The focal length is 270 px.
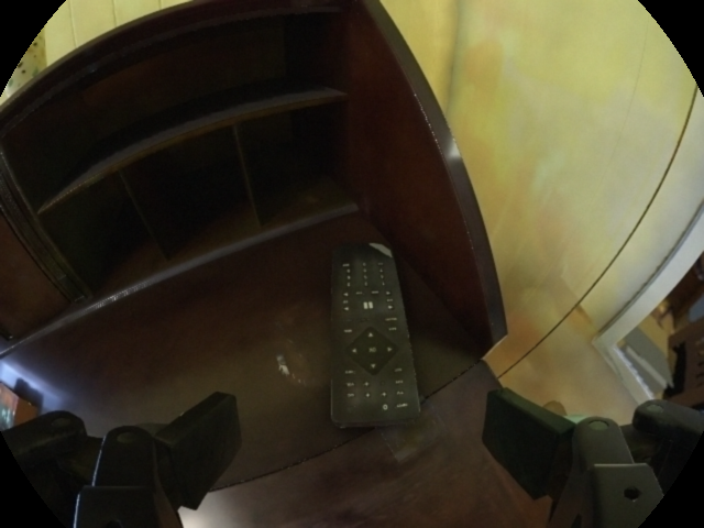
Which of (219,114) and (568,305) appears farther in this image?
(568,305)

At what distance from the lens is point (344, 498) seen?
129mm

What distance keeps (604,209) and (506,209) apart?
269 mm

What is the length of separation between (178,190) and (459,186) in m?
0.42

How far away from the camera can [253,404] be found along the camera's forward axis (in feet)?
0.56

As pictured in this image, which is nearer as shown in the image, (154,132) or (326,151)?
(154,132)

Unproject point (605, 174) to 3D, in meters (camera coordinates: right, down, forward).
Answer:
(0.474, -0.168, 0.321)

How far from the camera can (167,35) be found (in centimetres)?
11.9

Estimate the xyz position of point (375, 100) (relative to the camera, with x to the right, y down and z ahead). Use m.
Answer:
(0.021, -0.144, 0.206)

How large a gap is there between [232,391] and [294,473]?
7.8 centimetres

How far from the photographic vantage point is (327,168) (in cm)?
37.1

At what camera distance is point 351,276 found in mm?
221

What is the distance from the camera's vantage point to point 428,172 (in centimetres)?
18.7

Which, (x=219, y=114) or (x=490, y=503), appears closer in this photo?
(x=490, y=503)

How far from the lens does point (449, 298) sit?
221 millimetres

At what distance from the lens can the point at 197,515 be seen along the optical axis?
0.11 m
